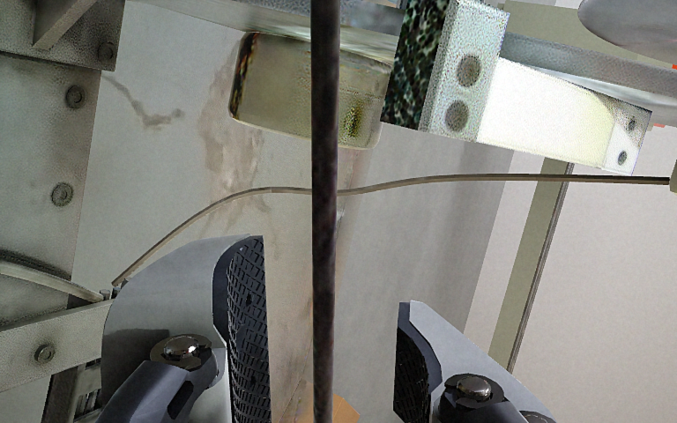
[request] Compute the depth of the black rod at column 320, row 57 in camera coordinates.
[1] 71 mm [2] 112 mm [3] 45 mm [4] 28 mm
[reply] [2]
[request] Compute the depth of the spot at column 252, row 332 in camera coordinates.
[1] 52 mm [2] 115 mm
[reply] [2]
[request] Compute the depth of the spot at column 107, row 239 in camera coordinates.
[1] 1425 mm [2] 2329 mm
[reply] [1]
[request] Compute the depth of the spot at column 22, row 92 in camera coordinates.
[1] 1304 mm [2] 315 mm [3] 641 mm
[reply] [2]
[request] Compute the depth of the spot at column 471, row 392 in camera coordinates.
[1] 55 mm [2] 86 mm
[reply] [2]
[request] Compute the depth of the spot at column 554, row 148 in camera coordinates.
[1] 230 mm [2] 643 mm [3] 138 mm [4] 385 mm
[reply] [1]
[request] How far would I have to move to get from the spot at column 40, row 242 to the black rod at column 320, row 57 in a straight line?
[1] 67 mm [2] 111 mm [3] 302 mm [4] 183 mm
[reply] [3]
